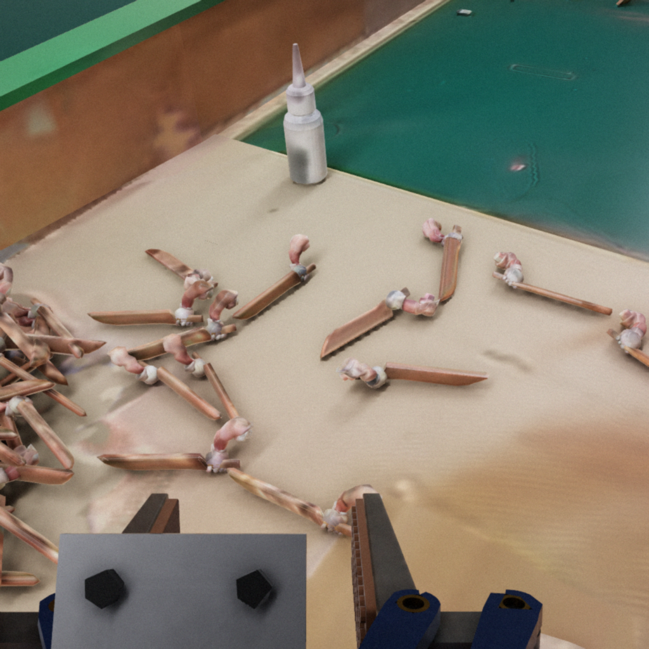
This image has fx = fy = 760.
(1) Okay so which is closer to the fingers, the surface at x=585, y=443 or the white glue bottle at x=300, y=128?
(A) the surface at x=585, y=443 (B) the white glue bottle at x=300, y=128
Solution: A
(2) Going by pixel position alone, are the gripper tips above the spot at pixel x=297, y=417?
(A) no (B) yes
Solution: A
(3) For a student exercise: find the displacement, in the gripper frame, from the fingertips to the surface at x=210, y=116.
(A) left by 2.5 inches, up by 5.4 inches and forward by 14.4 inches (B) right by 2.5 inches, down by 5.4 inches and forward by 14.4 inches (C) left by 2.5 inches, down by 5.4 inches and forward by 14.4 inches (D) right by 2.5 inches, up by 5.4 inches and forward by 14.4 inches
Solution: A
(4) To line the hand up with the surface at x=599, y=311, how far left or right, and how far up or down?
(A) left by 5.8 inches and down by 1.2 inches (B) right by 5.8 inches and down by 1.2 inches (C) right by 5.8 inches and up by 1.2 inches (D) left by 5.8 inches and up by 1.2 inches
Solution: C
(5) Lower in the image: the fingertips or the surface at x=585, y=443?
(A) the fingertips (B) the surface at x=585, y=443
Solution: A
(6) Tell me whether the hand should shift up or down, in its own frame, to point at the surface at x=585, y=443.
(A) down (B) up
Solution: A
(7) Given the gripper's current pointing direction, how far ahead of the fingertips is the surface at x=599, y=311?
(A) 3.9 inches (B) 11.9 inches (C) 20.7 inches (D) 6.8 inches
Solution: D
